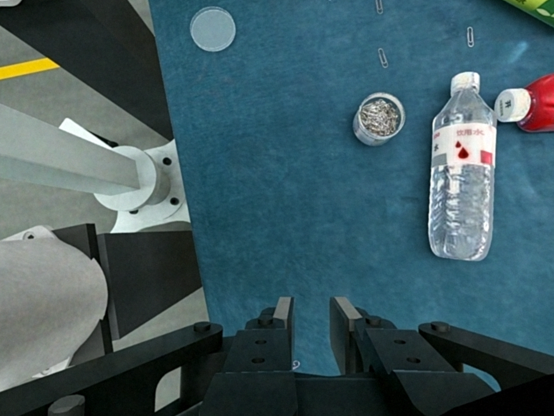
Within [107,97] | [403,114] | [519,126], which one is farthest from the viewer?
[107,97]

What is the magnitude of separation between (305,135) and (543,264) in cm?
35.9

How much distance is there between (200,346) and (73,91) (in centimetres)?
147.5

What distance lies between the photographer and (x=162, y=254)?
0.57 metres

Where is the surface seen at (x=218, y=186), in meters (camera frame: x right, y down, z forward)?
(-0.078, -0.030, 0.404)

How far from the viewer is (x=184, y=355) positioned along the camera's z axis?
0.08 m

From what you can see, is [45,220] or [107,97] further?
[45,220]

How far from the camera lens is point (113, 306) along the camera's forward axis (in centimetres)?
40.5

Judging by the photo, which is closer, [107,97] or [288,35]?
[288,35]

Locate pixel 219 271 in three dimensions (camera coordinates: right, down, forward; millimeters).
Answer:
(-74, 83, 397)

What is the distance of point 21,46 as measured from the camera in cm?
125.1

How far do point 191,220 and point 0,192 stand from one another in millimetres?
1251

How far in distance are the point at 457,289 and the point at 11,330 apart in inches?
19.03

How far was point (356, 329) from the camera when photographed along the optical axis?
89 millimetres

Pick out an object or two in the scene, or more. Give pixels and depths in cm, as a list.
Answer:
- clear water bottle (467,130): 32.2 cm
- clear round lid (220,27): 41.7 cm

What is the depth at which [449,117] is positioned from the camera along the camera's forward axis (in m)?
0.34

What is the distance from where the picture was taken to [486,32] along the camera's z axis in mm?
393

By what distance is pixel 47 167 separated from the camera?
19.77 inches
